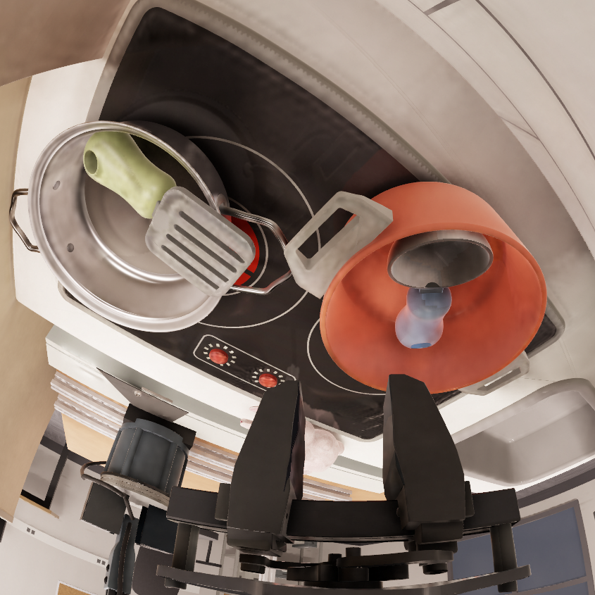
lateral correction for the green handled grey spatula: 5.5 cm left
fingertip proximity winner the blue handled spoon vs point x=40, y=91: the blue handled spoon
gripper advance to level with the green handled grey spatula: 3.4 cm
